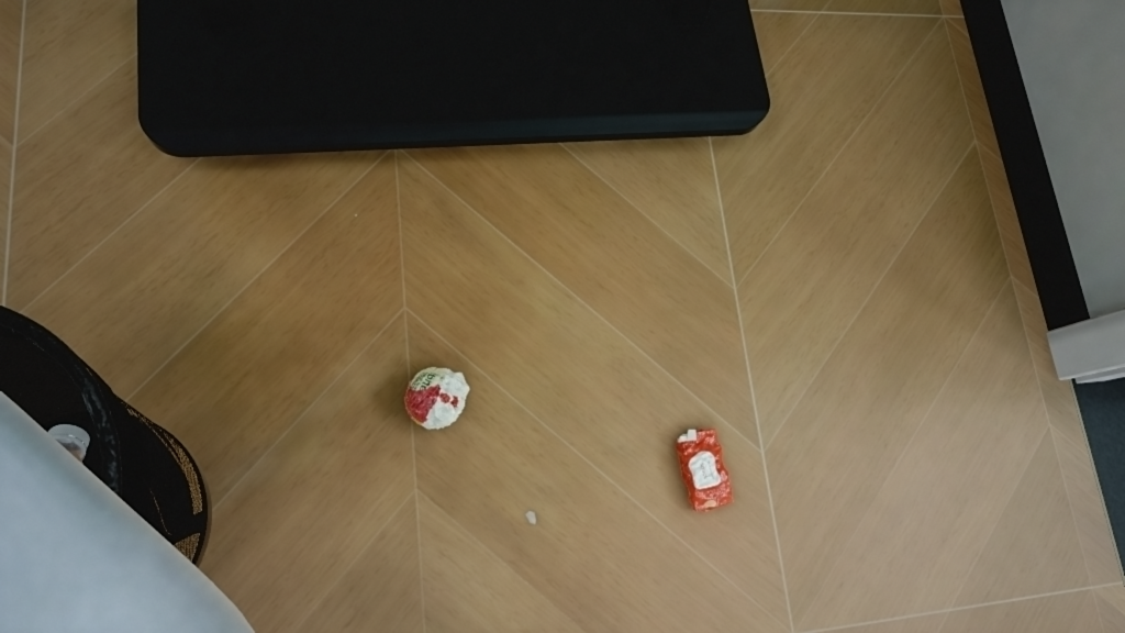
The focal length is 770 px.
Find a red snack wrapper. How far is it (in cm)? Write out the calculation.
Position in the image: (712, 487)
Opposite edges: (694, 429), (714, 508)
Span in pixels = √((714 − 694)² + (508 − 429)²) = 81 px
True span ≈ 8.9 cm
Distance from the camera = focal length × true span / span in pixels = 770 × 8.9 / 81 = 84.6 cm
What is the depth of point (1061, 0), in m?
0.983
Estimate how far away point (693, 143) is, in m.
0.990
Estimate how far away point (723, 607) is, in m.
0.845
